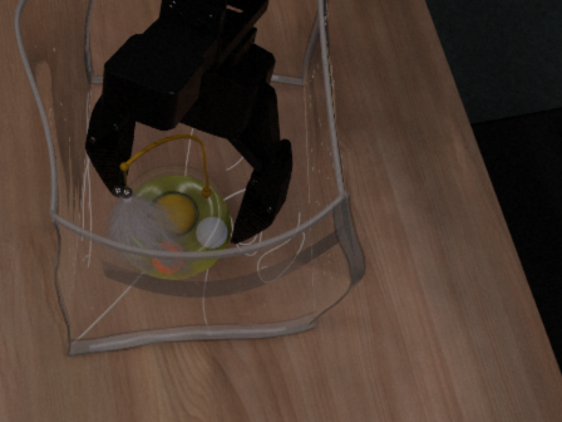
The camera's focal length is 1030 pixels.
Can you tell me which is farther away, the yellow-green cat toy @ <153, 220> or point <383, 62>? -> point <383, 62>
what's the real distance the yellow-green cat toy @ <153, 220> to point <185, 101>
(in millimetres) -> 103
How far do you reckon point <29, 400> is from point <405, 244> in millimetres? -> 315
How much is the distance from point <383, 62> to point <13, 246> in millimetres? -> 356
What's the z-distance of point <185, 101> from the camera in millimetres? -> 593
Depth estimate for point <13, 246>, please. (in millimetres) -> 831
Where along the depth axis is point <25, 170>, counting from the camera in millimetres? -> 859
